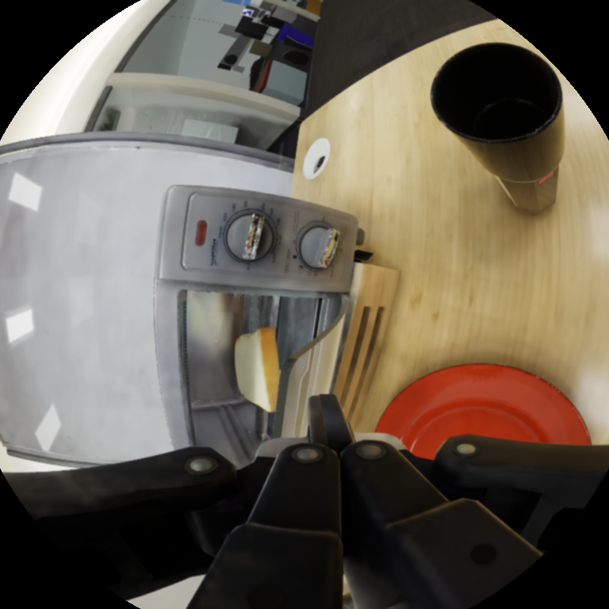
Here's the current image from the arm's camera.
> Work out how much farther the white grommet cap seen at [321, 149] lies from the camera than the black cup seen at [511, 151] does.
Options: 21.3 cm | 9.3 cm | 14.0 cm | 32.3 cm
32.3 cm
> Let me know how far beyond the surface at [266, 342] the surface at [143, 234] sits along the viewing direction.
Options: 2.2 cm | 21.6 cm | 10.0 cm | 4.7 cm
21.6 cm
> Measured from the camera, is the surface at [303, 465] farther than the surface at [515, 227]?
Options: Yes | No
No
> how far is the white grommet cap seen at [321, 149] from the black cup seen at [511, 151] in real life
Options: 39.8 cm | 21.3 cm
39.8 cm
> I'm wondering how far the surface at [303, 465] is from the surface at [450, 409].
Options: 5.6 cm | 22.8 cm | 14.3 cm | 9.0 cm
22.8 cm
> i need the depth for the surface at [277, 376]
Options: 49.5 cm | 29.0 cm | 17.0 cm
29.0 cm
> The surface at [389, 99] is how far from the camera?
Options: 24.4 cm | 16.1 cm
24.4 cm
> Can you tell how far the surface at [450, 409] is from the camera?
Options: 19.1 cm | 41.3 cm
19.1 cm
